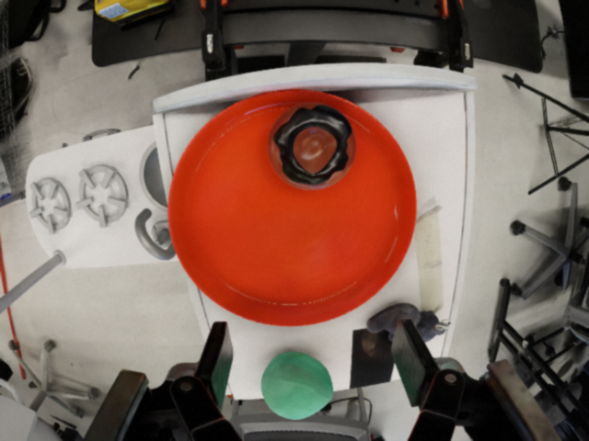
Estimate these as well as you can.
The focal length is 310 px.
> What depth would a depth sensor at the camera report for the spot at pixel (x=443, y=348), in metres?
Approx. 0.292 metres.
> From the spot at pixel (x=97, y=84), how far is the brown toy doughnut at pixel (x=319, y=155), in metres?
Approx. 1.119 metres.
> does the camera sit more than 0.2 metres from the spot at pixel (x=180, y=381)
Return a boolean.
False
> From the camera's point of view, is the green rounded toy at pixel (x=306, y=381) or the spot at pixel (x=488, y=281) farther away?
The spot at pixel (x=488, y=281).
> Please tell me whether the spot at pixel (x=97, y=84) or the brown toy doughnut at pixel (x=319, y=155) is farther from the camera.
The spot at pixel (x=97, y=84).
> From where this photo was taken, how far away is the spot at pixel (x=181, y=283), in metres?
Approx. 1.158 metres.
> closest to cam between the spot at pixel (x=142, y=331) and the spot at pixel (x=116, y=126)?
The spot at pixel (x=116, y=126).
